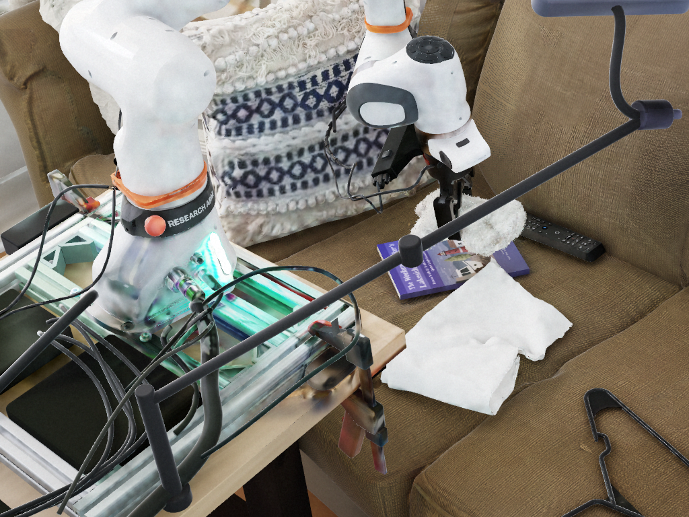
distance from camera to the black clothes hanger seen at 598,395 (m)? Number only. 2.06
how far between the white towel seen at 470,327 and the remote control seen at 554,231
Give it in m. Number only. 0.31
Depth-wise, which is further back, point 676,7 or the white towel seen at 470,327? white towel seen at 470,327
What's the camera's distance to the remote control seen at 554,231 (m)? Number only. 2.40
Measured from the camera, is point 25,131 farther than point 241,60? yes
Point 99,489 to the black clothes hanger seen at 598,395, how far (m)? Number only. 0.79
